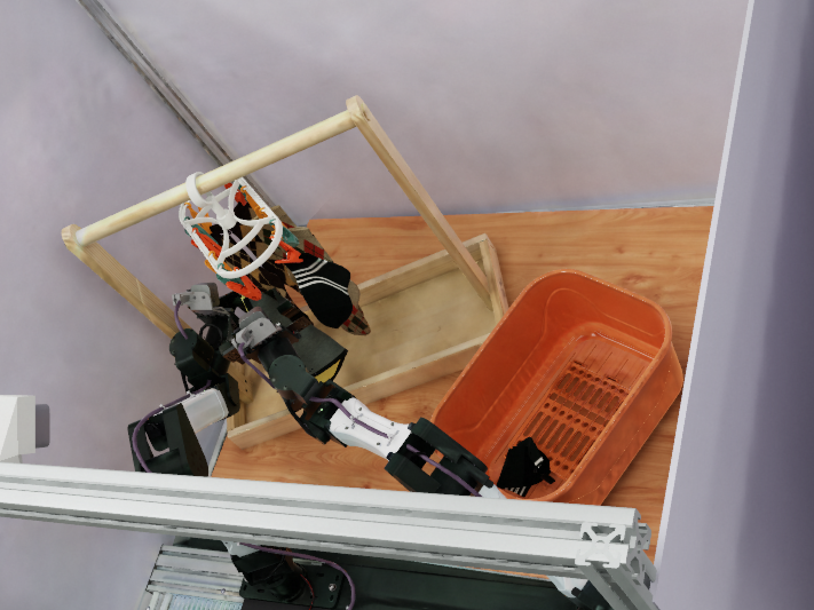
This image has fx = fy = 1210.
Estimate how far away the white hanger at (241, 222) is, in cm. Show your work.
Physical span ≈ 12.6 cm
Edges: (205, 255), (264, 202)
Apparent span = √((264 - 205)² + (255 - 202)²) = 79 px
Distance from the camera = focal length · physical span / apparent span = 1210 · 12.6 / 79 = 193.0 cm
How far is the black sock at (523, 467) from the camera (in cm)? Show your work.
Physical span ≈ 9.2 cm
Edges: (498, 480), (547, 456)
Apparent span = √((547 - 498)² + (480 - 456)²) = 55 px
Distance from the camera = focal length · physical span / apparent span = 1210 · 9.2 / 55 = 202.4 cm
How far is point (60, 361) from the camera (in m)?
2.064
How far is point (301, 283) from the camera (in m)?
1.955
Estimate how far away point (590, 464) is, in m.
1.800
